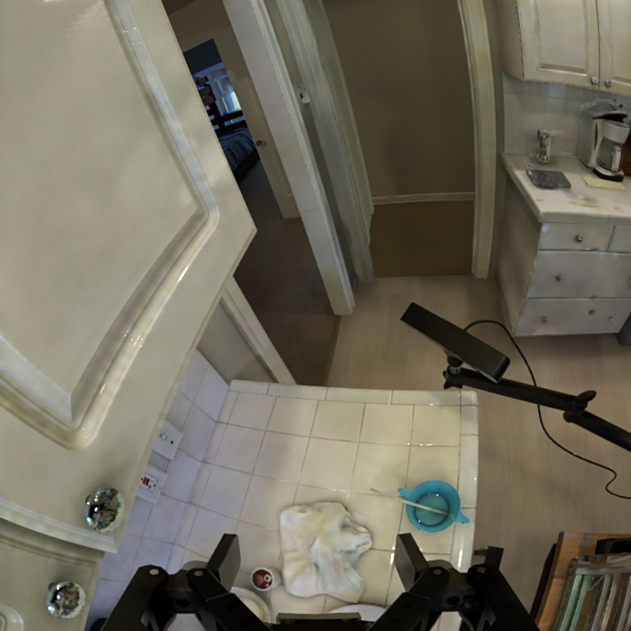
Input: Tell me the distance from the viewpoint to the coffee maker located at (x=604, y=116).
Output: About 0.833 meters.
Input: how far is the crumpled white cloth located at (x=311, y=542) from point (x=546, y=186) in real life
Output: About 1.539 meters.
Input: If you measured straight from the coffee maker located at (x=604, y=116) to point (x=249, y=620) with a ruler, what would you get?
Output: About 1.846 meters.
